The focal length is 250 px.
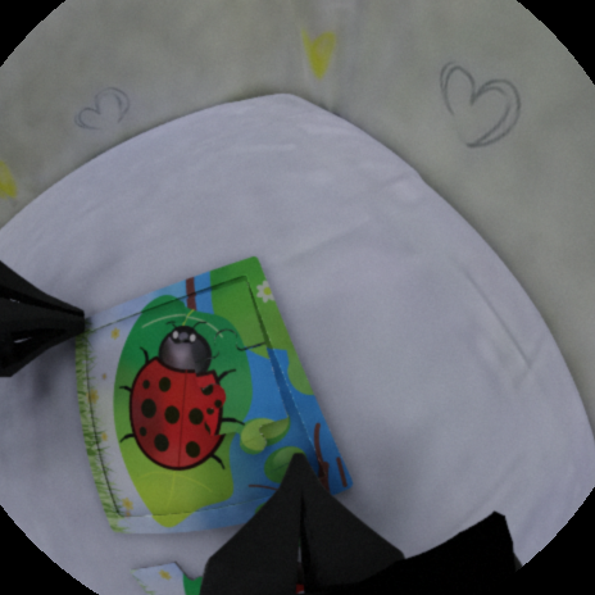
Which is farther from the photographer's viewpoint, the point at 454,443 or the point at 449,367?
the point at 449,367

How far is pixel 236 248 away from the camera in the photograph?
6.67 inches

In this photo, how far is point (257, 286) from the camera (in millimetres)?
150

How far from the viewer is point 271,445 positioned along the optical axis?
111 millimetres

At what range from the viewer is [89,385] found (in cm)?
11.6

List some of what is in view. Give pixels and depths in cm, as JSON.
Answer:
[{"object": "ladybug puzzle board", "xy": [146, 466], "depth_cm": 9.9}]

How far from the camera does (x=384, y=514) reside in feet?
0.306

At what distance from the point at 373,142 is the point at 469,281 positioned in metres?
0.192

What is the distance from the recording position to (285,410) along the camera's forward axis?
11.7 cm

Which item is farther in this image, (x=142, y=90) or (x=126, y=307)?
(x=142, y=90)

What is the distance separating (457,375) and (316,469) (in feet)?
0.327

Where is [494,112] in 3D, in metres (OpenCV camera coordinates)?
(0.149, -0.135, 0.108)

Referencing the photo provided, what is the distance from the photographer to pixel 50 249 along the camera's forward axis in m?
0.173

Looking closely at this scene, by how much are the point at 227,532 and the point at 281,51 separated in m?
0.546

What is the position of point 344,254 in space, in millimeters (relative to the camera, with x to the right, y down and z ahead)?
(32, -29, 168)

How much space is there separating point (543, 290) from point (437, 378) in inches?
5.35

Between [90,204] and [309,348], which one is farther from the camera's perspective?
[90,204]

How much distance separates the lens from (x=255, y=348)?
132 millimetres
